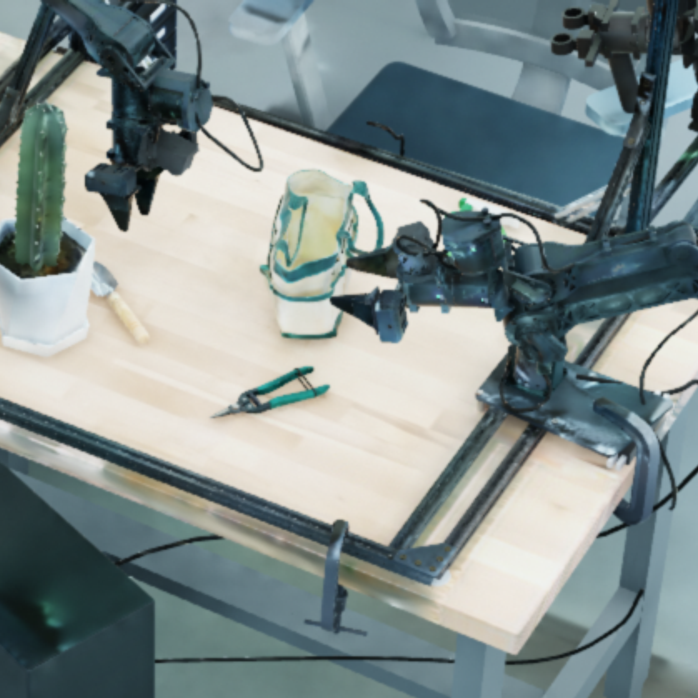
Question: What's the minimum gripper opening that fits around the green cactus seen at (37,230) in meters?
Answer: around 0.06 m

